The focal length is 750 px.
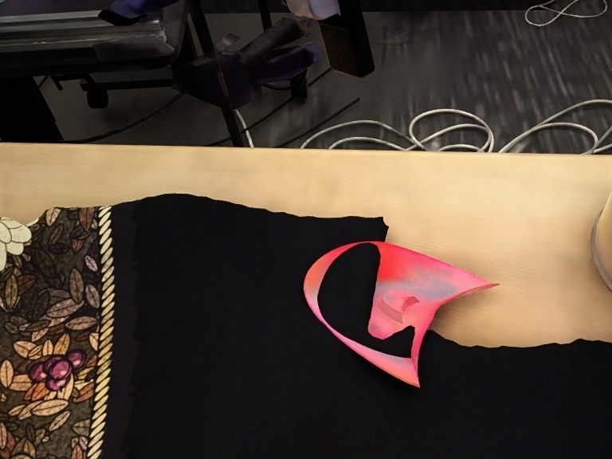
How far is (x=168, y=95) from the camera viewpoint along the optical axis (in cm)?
199.8

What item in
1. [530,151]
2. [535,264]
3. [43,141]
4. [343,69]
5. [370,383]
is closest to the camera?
[343,69]

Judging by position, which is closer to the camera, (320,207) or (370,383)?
(370,383)

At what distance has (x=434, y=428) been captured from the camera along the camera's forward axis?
1.143 ft

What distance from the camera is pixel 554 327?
0.38 metres

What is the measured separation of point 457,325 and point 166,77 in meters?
1.61

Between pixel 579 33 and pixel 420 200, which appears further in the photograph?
pixel 579 33

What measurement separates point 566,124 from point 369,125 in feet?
1.51

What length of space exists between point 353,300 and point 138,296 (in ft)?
0.38

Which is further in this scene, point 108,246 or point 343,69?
point 108,246

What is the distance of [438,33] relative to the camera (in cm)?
200.8

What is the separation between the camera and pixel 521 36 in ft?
6.42

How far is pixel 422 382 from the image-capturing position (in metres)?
0.36

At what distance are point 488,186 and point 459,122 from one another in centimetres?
140.5

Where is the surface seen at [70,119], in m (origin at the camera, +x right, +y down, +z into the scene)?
(-0.628, -0.294, 1.991)

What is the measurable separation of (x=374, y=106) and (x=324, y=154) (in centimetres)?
143.4

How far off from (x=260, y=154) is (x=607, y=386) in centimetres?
24.4

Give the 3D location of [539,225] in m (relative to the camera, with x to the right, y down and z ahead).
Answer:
(0.130, -0.002, 0.418)

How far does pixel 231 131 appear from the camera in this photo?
86.9cm

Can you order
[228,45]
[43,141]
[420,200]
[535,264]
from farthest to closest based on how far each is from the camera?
[43,141] > [228,45] > [420,200] > [535,264]

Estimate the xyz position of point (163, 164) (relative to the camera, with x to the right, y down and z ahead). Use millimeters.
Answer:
(-91, -42, 480)

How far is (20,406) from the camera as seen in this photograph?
1.223 feet

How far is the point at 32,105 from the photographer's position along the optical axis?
96.7cm
